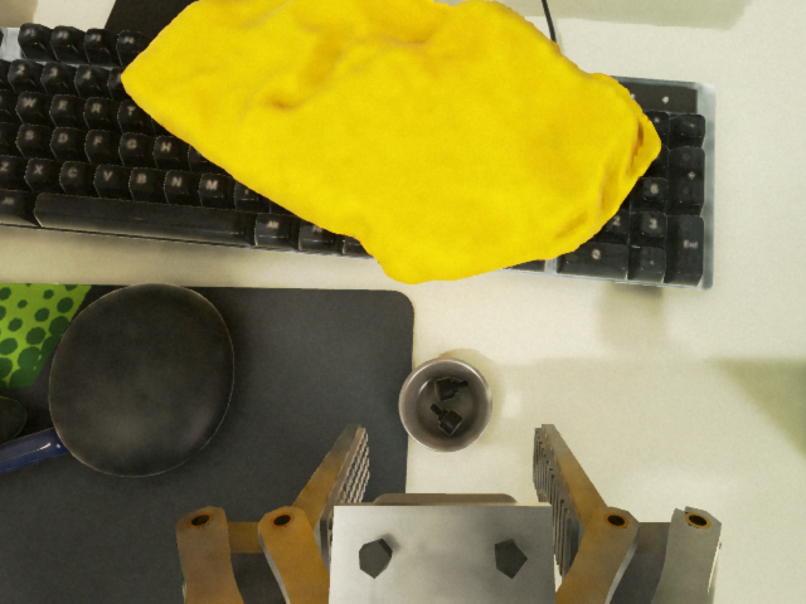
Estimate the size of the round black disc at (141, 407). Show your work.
Real size ≈ 9.2 cm
Edges: (141, 283), (141, 476)
Apparent size = 476 − 283 = 193 px
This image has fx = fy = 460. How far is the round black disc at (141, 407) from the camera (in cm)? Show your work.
Distance = focal length × real size ÷ apparent size = 460 × 9.2 ÷ 193 = 21.9 cm
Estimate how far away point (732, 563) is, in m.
0.211
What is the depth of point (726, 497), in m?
0.220
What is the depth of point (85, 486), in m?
0.218
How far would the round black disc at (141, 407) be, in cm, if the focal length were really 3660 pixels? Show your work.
Distance = focal length × real size ÷ apparent size = 3660 × 9.2 ÷ 193 = 174.5 cm
